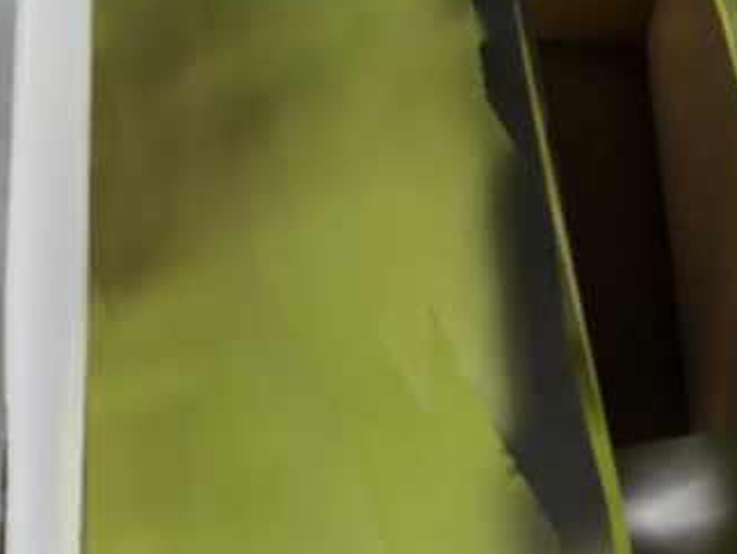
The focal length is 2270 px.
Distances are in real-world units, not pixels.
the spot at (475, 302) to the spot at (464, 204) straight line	0.9 centimetres
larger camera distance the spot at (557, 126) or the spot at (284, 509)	the spot at (557, 126)
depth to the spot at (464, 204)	18.0 centimetres
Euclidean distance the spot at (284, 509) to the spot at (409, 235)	2.4 centimetres
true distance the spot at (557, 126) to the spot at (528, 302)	16.0 centimetres
